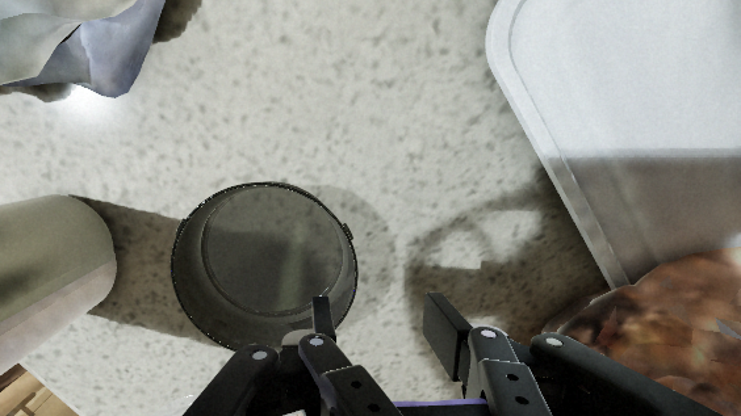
Distance of the spot at pixel (432, 190) from the gripper fingertips? Tell me briefly.
11.6 cm.
Tell me whether the spot at pixel (696, 293) sits left of the fingers.
no
What forward distance along the tool axis separates the fingertips from the spot at pixel (696, 293)? Tell me briefly.
4.1 cm ahead.
